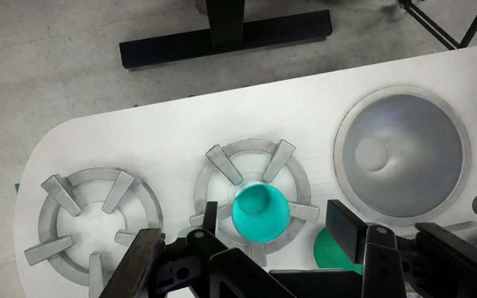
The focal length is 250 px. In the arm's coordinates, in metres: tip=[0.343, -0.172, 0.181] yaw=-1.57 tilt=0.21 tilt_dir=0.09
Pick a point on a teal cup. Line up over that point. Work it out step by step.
Teal cup: at (269, 218)
Spot straight below the gripper: (255, 186)
Offset right in the picture ≈ 0.011 m
Offset up in the picture ≈ -0.027 m
Picture right, in the arm's axes = (cos(yaw), sin(yaw)) = (cos(-1.57), sin(-1.57)) = (0.001, -1.000)
Picture up, in the arm's axes = (-sin(yaw), cos(yaw)) = (1.000, 0.001)
Move = offset right × picture right + offset up × picture up = 0.011 × (0.001, -1.000) + (-0.027) × (1.000, 0.001) = (-0.027, -0.011) m
New position = tip + move = (0.343, -0.172) + (-0.027, -0.011) = (0.316, -0.183) m
Distance to move = √((-0.027)² + (-0.011)²) = 0.029 m
Lined up before moving (within 0.02 m)? 0.029 ≥ 0.02, so no
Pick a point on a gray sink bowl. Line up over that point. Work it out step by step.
Gray sink bowl: at (395, 140)
Spot straight below the gripper: (255, 186)
Offset right in the picture ≈ 0.206 m
Offset up in the picture ≈ 0.052 m
Picture right, in the arm's axes = (cos(yaw), sin(yaw)) = (cos(-1.57), sin(-1.57)) = (0.001, -1.000)
Picture up, in the arm's axes = (-sin(yaw), cos(yaw)) = (1.000, 0.001)
Move = offset right × picture right + offset up × picture up = 0.206 × (0.001, -1.000) + 0.052 × (1.000, 0.001) = (0.052, -0.206) m
New position = tip + move = (0.343, -0.172) + (0.052, -0.206) = (0.395, -0.378) m
Distance to move = √(0.052² + (-0.206)²) = 0.212 m
Lined up before moving (within 0.02 m)? 0.212 ≥ 0.02, so no
